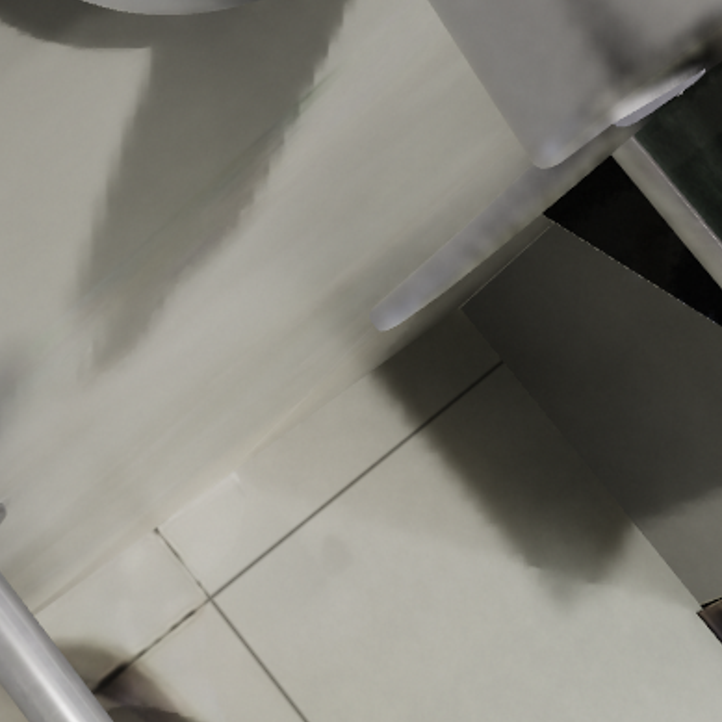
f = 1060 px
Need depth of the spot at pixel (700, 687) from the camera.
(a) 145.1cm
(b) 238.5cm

(a) 145.1cm

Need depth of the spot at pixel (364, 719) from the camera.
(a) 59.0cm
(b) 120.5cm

(b) 120.5cm

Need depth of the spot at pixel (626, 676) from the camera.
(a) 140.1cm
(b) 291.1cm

(a) 140.1cm

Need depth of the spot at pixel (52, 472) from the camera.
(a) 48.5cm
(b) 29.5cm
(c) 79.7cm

(a) 48.5cm

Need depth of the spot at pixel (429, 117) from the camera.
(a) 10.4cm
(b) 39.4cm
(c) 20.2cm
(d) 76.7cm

(b) 39.4cm

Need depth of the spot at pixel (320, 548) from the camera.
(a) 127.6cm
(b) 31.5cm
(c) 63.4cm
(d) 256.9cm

(a) 127.6cm

